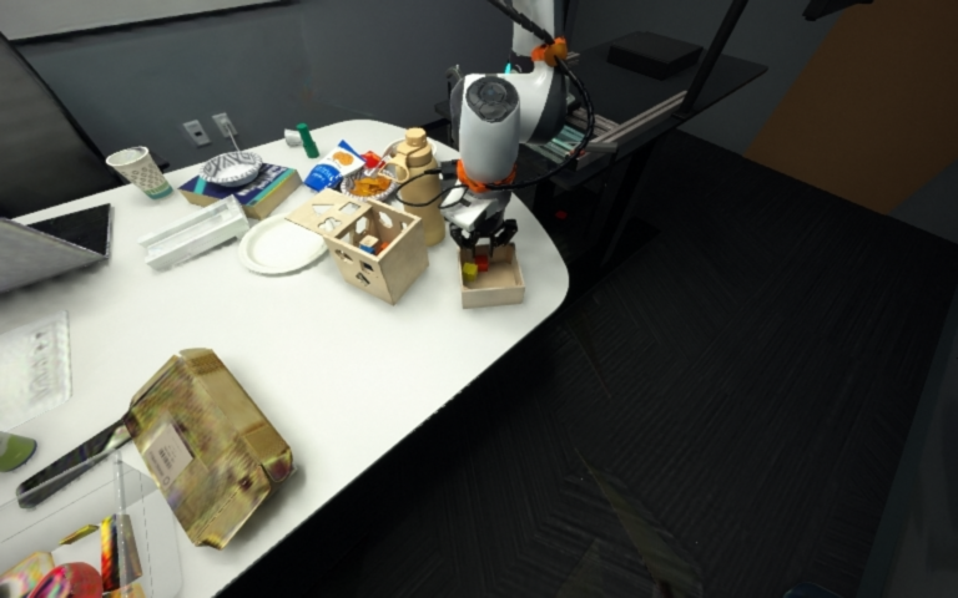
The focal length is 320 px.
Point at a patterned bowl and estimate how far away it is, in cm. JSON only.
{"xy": [222, 166], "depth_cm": 89.9}
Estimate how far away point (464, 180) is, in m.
0.495
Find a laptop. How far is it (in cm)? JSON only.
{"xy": [65, 244], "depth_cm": 66.7}
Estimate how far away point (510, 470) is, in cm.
116.9
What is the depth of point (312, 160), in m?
1.031
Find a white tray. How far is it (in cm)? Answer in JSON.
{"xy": [201, 238], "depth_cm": 75.4}
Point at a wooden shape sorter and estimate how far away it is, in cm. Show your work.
Location: (403, 251)
Endpoints: (298, 207), (424, 270)
Apparent span = √((424 − 298)² + (270 − 207)²) = 141 px
Actual span ≈ 29.3 cm
Distance = focal length × actual span / apparent span = 320 × 29.3 / 141 = 66.5 cm
